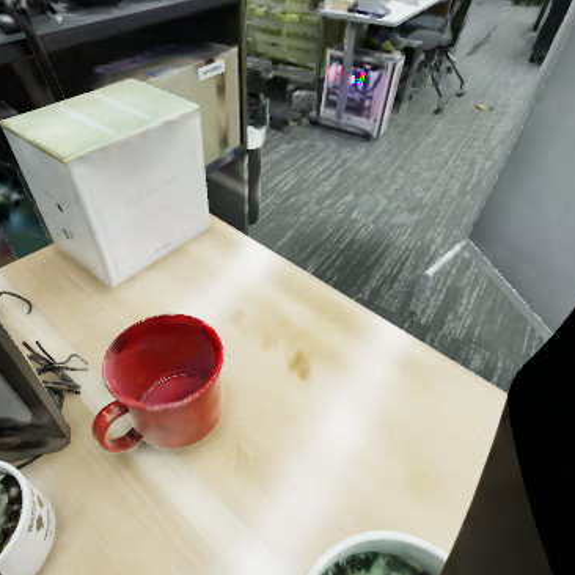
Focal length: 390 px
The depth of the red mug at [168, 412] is 267 mm.
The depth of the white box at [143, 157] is 406 mm.
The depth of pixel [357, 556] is 156 mm.
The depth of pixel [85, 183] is 365 mm.
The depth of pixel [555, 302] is 1432 mm.
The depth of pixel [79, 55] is 1009 mm.
